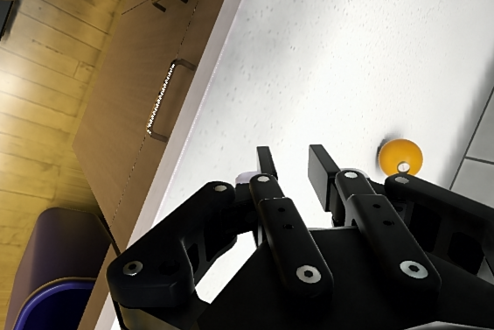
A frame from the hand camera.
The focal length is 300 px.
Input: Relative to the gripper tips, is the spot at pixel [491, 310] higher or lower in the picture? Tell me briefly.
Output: In the picture, the spot at pixel [491, 310] appears lower than the gripper tips.
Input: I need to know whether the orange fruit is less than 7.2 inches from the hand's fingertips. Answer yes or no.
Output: no
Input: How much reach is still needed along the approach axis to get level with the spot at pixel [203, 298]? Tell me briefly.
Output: 3.6 inches more.
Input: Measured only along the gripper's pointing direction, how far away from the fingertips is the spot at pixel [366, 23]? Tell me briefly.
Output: 10.0 inches or so.
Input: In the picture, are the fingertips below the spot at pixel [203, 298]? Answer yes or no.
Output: No.
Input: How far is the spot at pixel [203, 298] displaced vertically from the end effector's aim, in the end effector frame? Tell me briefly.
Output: Should be 8.4 inches down.
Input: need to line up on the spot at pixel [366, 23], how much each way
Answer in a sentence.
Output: I'd say 5.3 inches right and 2.9 inches up.
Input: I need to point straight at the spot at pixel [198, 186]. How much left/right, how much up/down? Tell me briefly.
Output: Approximately 2.6 inches left and 3.0 inches down.
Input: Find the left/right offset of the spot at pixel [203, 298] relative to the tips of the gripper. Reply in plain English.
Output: 2.6 inches left to line up with the spot at pixel [203, 298].
